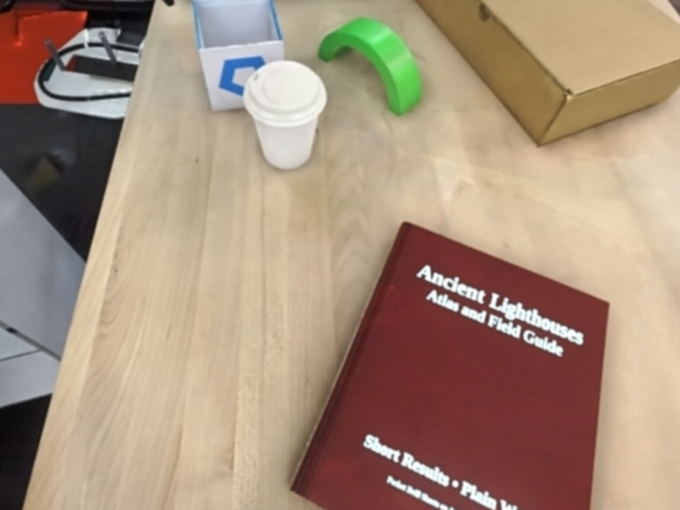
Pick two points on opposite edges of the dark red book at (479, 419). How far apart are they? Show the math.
Actual span ≈ 19.9 cm
Opposite edges: (343, 362), (593, 468)
Span in pixels = √((593 - 343)² + (468 - 362)²) = 272 px
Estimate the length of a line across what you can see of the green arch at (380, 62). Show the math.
Actual span ≈ 13.0 cm
Opposite edges: (336, 29), (420, 92)
Span in pixels = √((420 - 336)² + (92 - 29)²) = 105 px
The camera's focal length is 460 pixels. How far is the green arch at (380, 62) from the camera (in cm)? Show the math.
Depth = focal length · actual span / span in pixels = 460 · 13.0 / 105 = 57.0 cm
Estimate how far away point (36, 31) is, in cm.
192.0
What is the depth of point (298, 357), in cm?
41.1
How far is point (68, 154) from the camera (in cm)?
158.9
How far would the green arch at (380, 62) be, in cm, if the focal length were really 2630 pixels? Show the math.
Depth = focal length · actual span / span in pixels = 2630 · 13.0 / 105 = 325.6 cm
